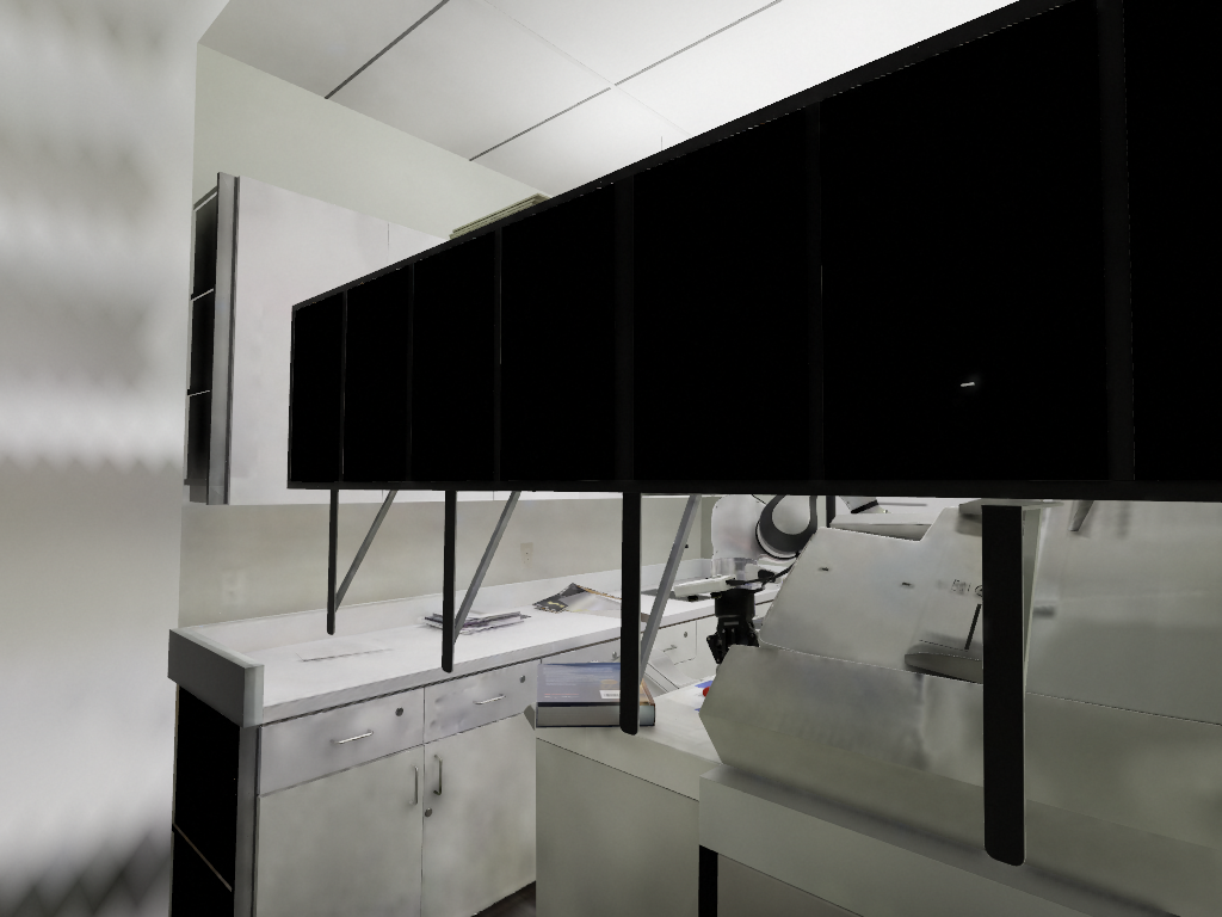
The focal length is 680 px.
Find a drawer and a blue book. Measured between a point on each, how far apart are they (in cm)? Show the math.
Drawer: at (442, 713), depth ≈ 199.8 cm
Blue book: at (587, 684), depth ≈ 118.7 cm
Gap in the image plane ≈ 57.8 cm
Depth gap = 199.8 − 118.7 = 81.1 cm
Straight-line distance = √(gap in the image plane² + depth gap²) = √(57.8² + 81.1²) = 99.6 cm
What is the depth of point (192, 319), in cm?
206.2
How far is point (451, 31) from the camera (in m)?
2.02
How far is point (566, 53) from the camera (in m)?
2.11
